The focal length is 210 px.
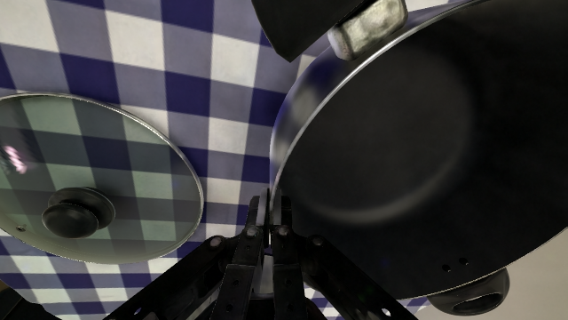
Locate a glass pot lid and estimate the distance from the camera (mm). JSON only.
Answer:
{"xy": [128, 179], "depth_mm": 226}

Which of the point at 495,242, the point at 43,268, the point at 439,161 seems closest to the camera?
the point at 495,242

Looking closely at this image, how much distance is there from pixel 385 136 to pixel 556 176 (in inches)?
5.30

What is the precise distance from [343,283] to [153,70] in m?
0.23

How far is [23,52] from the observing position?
0.18 meters

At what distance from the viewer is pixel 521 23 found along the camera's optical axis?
132mm

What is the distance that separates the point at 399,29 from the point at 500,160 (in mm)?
217

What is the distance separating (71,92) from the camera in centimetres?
20.5

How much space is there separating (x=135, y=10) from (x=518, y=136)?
1.193ft

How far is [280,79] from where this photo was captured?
8.75 inches

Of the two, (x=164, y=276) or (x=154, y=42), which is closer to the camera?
(x=164, y=276)

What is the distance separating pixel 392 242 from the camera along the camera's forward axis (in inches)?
10.18

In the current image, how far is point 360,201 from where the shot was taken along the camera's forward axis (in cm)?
27.8

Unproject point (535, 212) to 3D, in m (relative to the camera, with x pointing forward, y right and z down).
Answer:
(0.188, 0.225, 0.046)

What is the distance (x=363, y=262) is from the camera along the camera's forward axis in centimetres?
23.8

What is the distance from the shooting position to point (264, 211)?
13.2 cm

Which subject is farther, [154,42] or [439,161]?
[439,161]

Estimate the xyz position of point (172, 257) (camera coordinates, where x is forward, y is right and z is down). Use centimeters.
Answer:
(33.5, -17.6, 15.4)
